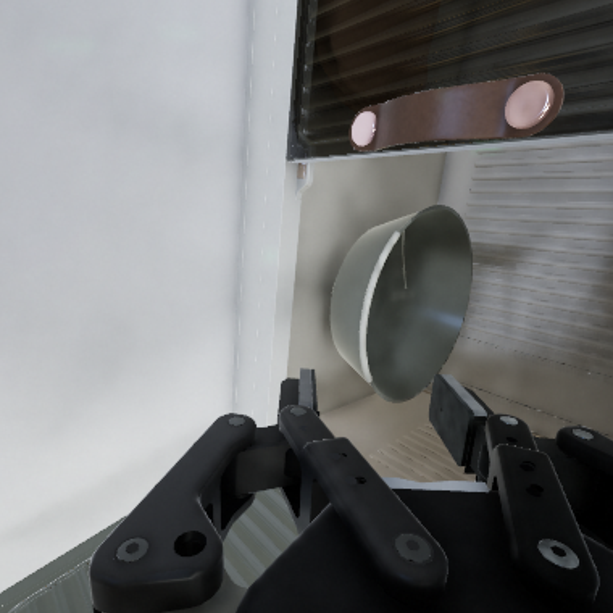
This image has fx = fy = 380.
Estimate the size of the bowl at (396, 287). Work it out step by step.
Real size ≈ 16.6 cm
Edge pixels: (371, 386), (430, 206)
Size in the image = √((430 − 371)² + (386 − 206)²) = 189 px
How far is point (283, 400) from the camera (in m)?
0.14
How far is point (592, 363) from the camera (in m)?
0.36
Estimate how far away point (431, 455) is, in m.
0.34
